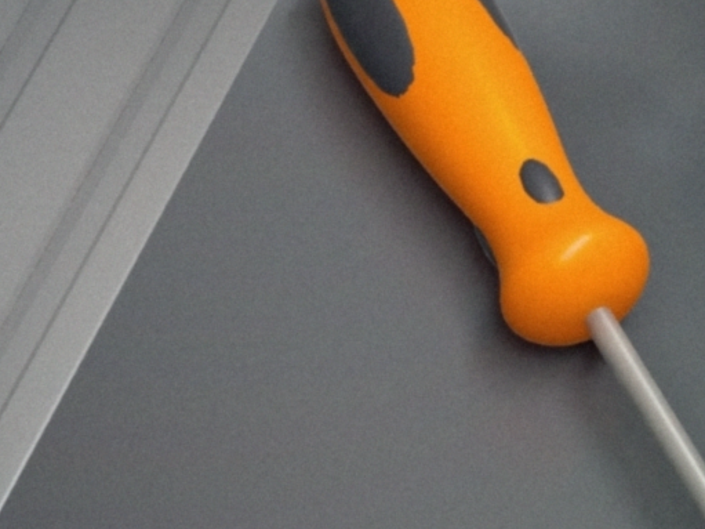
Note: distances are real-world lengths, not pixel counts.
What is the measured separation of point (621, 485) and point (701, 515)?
2.8 cm

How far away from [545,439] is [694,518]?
34 millimetres

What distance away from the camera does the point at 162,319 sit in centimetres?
91.1

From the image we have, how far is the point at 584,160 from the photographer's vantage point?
0.945 metres

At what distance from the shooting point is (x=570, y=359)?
0.913 metres

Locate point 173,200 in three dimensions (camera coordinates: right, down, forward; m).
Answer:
(-0.037, -0.013, 0.930)

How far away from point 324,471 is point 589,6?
138 millimetres

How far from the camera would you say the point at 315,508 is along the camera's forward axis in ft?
2.905

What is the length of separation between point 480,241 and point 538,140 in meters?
0.023

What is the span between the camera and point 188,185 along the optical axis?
0.933 m

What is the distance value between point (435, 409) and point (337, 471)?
2.6cm

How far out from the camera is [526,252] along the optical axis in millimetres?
892

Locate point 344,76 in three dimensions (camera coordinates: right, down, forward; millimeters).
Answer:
(-2, -40, 954)

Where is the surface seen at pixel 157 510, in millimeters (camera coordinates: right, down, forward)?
(-38, 48, 882)

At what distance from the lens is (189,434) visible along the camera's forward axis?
89.4 cm

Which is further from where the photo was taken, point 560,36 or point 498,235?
point 560,36

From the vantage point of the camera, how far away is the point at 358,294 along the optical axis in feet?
3.015

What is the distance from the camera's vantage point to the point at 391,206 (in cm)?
93.4

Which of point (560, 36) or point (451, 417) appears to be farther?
point (560, 36)

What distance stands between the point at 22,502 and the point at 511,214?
4.45 inches
